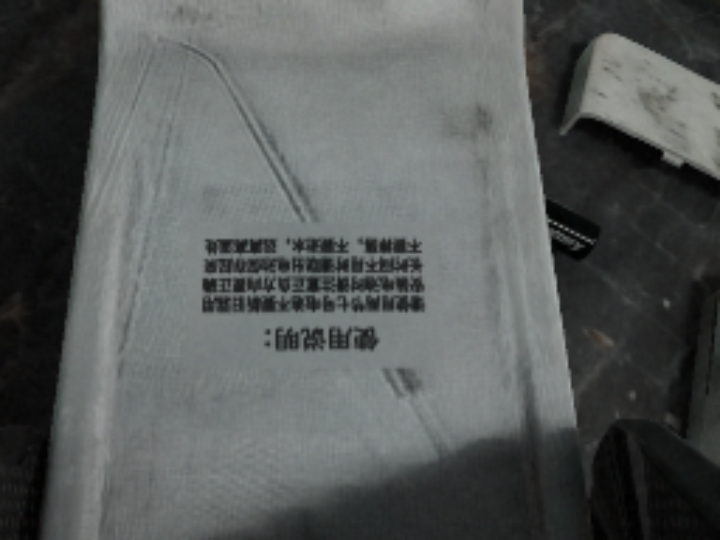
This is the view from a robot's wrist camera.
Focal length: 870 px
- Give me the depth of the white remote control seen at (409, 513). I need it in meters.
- Around 0.082 meters
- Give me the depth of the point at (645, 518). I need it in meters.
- Around 0.074 meters
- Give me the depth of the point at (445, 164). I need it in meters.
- Around 0.102 meters
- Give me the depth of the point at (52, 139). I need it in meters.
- Around 0.183 meters
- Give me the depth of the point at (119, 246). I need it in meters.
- Around 0.095 meters
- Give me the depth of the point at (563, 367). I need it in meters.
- Around 0.089 meters
